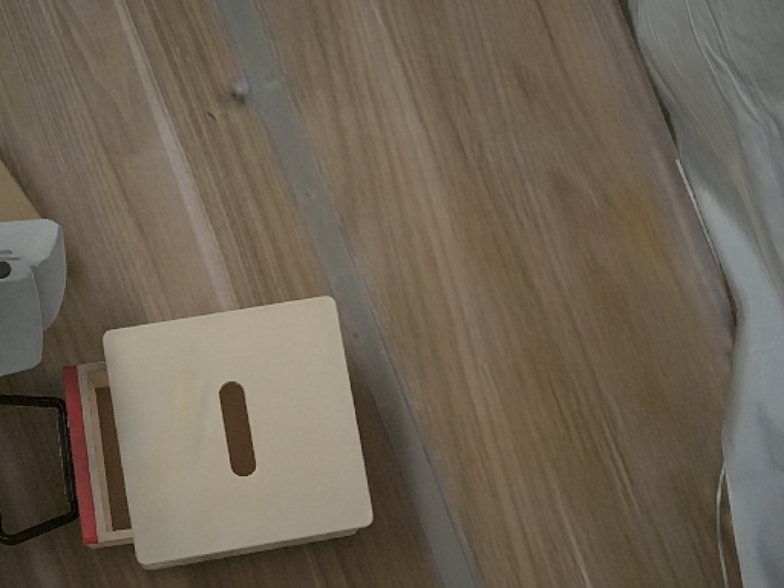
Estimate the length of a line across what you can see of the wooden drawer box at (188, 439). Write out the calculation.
Actual size ≈ 19.6 cm
Edges: (61, 461), (355, 412)
Size in pixels = √((355 − 61)² + (461 − 412)²) = 298 px
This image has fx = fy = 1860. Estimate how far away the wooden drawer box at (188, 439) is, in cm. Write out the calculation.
Distance = focal length × actual size ÷ size in pixels = 1860 × 19.6 ÷ 298 = 122.3 cm
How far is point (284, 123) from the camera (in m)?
1.32
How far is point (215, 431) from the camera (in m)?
1.17
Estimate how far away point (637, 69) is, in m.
1.35
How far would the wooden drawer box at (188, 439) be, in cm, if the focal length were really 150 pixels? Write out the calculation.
Distance = focal length × actual size ÷ size in pixels = 150 × 19.6 ÷ 298 = 9.9 cm
